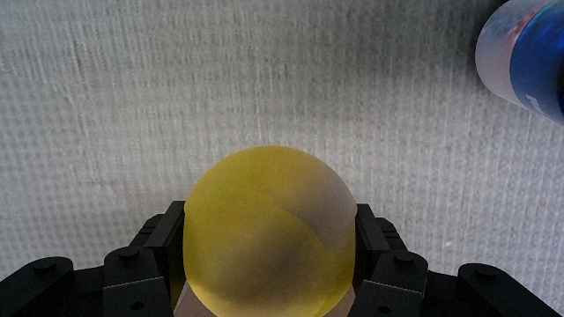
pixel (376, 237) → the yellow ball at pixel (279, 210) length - 2.9 cm.
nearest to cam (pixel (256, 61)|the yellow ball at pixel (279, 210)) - The yellow ball at pixel (279, 210).
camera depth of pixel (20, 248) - 33.6 cm.
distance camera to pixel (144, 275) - 10.3 cm.
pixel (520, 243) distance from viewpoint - 32.9 cm.
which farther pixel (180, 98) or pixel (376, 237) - Pixel (180, 98).
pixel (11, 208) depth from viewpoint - 32.3 cm.
